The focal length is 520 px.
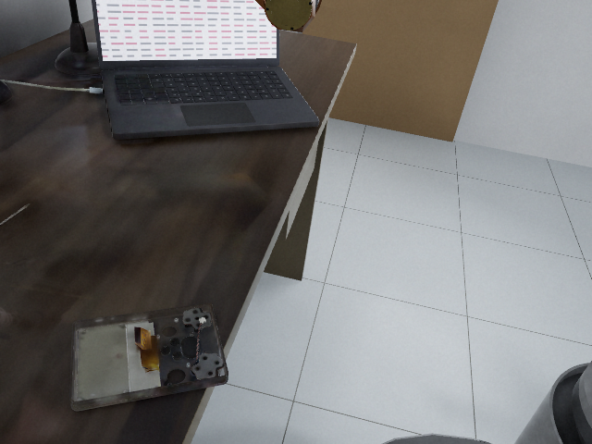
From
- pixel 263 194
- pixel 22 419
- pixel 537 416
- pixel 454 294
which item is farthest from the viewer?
pixel 454 294

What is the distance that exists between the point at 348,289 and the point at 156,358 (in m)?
1.239

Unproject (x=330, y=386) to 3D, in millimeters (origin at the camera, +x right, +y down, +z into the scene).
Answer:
(89, 422, 1338)

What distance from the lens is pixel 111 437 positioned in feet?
1.259

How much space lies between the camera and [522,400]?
1371 millimetres

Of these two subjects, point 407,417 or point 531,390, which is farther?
point 531,390

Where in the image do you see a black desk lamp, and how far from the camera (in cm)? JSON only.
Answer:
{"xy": [76, 64], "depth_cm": 89.2}

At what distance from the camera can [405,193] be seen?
84.40 inches

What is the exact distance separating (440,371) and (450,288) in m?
0.357

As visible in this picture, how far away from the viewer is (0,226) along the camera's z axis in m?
0.561

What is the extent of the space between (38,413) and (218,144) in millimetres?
456

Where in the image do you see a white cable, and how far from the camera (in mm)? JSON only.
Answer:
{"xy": [100, 92], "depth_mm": 846}

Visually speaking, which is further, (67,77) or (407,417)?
(407,417)

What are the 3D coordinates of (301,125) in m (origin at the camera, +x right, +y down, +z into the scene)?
(0.008, -0.153, 0.827)

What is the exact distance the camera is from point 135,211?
0.609 metres

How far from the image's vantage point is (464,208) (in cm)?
210.3

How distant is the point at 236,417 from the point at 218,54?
0.823 m

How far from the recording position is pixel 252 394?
1292 mm

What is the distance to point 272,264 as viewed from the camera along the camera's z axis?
163.2 centimetres
